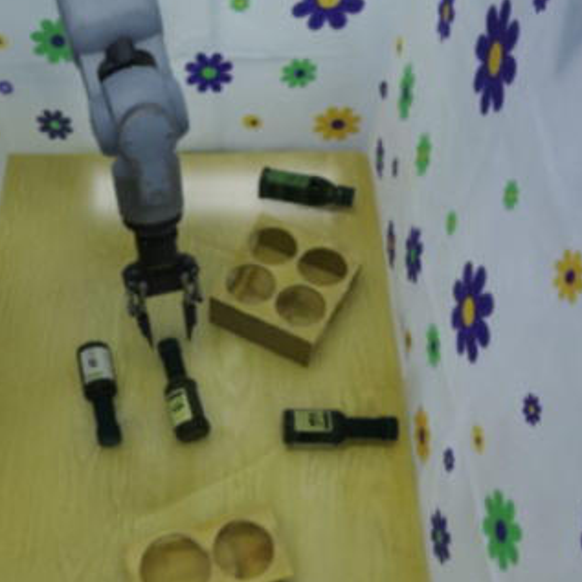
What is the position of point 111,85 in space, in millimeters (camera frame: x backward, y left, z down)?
(-694, 178, -199)

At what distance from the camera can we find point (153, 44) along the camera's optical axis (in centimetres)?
72.3

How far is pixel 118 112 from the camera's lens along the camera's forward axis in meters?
0.685

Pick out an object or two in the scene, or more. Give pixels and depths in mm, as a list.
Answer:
- small wooden bottle rack (202, 559): 800 mm
- light wooden bottle rack (279, 274): 998 mm
- dark green oil bottle (195, 415): 869 mm

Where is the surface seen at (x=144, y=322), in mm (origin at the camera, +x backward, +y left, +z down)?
(-862, 185, 39)

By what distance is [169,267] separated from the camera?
0.830 meters

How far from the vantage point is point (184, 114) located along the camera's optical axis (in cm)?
72.1

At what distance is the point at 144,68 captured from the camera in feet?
2.329

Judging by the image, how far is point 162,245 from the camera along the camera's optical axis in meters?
0.797

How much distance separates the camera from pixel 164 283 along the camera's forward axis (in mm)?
840

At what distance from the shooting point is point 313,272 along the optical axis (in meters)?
1.080
